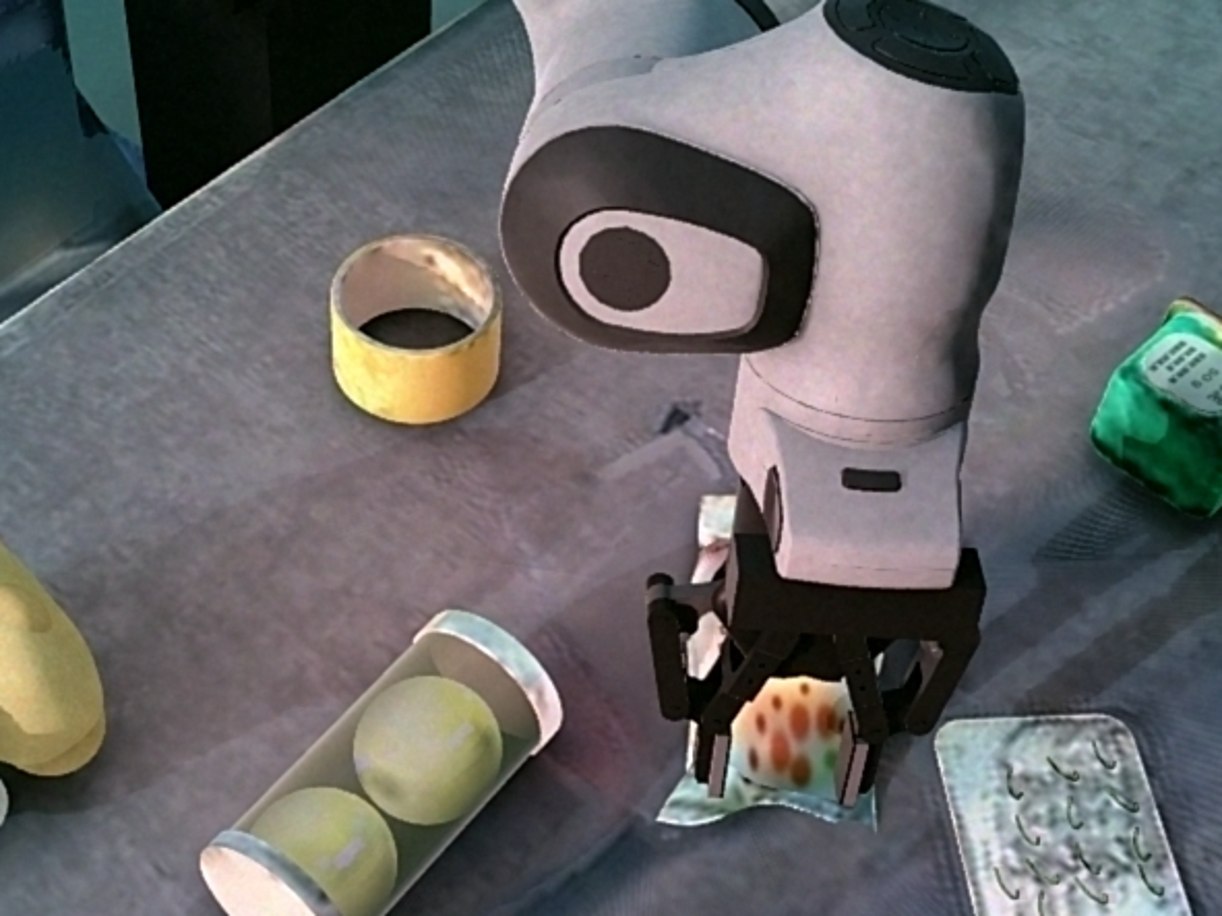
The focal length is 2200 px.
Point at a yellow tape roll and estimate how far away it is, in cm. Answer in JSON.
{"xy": [362, 276], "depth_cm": 113.4}
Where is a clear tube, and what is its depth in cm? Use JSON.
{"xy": [449, 745], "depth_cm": 92.9}
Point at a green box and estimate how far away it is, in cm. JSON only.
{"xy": [1220, 410], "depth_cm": 107.6}
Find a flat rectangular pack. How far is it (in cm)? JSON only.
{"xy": [1055, 886], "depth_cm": 98.4}
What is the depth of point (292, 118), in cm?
139.3
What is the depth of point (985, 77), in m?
0.728
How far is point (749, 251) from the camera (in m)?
0.739
